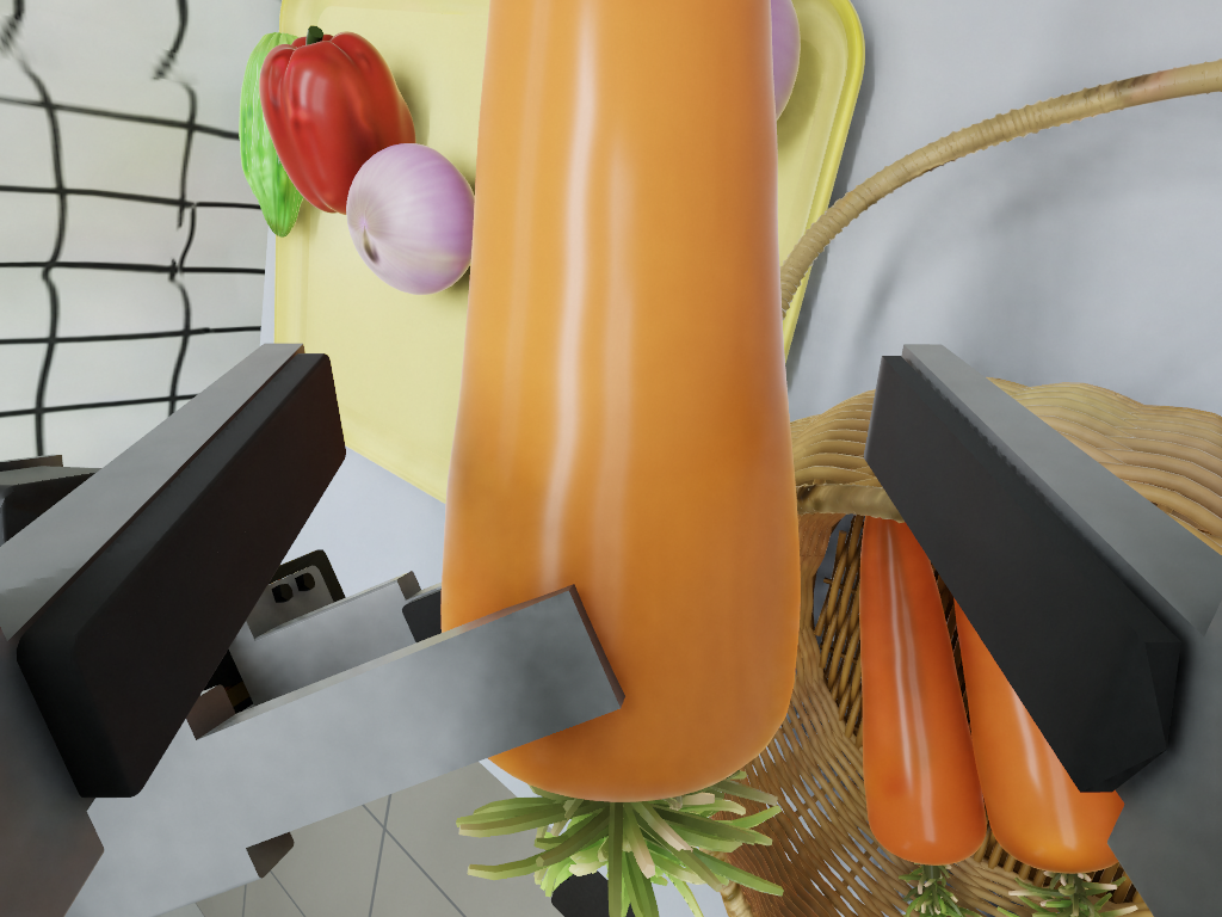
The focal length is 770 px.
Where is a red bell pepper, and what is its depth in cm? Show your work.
Location: (340, 124)
Edge pixels: (274, 146), (395, 86)
Size in the image = sqrt((395 - 274)^2 + (146 - 86)^2) = 135 px
True size: about 7.8 cm
Depth = focal length * true size / size in the image = 770 * 7.8 / 135 = 44.5 cm
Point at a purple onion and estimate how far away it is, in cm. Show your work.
Location: (397, 209)
Edge pixels: (405, 292), (413, 143)
Size in the image = sqrt((413 - 405)^2 + (292 - 143)^2) = 149 px
True size: about 8.0 cm
Depth = focal length * true size / size in the image = 770 * 8.0 / 149 = 41.3 cm
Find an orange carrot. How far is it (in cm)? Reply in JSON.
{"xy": [656, 463], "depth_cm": 8.0}
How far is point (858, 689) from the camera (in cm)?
34.6
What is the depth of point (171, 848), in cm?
8.8
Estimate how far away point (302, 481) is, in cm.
7.3
